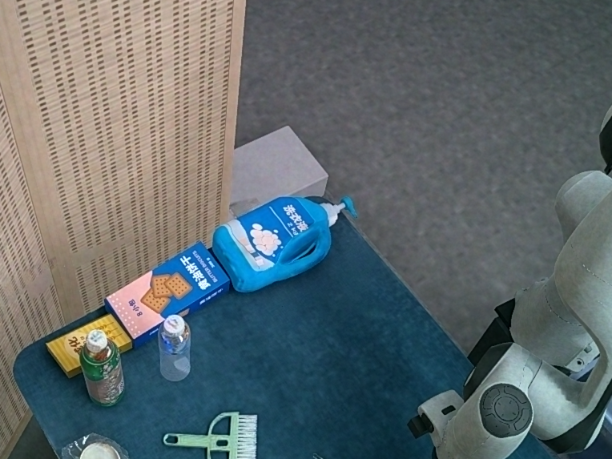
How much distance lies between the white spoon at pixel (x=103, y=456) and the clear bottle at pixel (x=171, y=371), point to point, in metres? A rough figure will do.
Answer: 0.2 m
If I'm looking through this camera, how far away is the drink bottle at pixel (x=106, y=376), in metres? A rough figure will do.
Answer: 1.3 m
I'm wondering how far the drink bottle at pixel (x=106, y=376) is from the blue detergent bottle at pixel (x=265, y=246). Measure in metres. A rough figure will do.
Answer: 0.4 m
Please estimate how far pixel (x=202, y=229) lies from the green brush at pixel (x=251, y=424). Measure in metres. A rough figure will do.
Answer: 0.9 m
